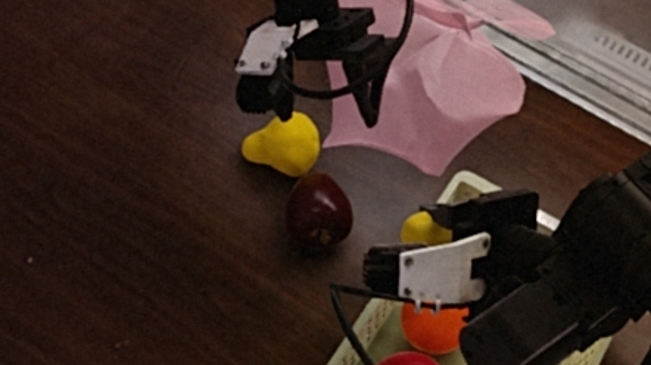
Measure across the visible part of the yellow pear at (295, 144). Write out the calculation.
Actual span ~ 6.9 cm
Endpoints: (259, 131), (318, 153)
Span in pixels = sqrt((318 - 259)**2 + (153 - 131)**2) = 63 px
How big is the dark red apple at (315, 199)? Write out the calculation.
Actual span ~ 8.0 cm
Endpoints: (311, 173), (324, 248)
Span in pixels = sqrt((324 - 311)**2 + (248 - 173)**2) = 76 px
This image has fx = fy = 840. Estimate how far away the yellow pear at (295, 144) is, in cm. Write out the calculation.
Distance from the camera = focal length * actual span / span in pixels = 840 * 6.9 / 63 = 92.0 cm
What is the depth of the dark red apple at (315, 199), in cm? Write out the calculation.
Distance from the camera = focal length * actual span / span in pixels = 840 * 8.0 / 76 = 88.4 cm
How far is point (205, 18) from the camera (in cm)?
104.0
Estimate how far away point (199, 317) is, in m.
0.86
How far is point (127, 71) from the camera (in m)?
0.99
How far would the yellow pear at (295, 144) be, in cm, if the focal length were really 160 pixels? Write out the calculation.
Distance from the camera = focal length * actual span / span in pixels = 160 * 6.9 / 63 = 17.5 cm
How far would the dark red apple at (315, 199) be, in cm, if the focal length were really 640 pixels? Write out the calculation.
Distance from the camera = focal length * actual span / span in pixels = 640 * 8.0 / 76 = 67.4 cm
